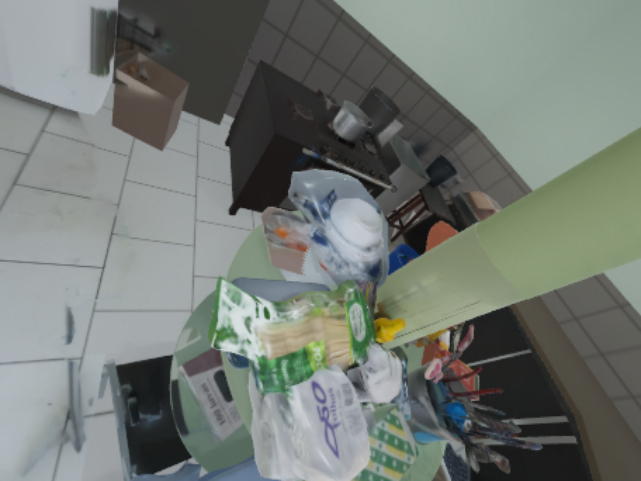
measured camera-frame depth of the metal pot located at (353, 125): 163cm
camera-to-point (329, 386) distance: 32cm
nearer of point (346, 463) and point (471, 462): point (346, 463)
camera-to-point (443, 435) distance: 45cm
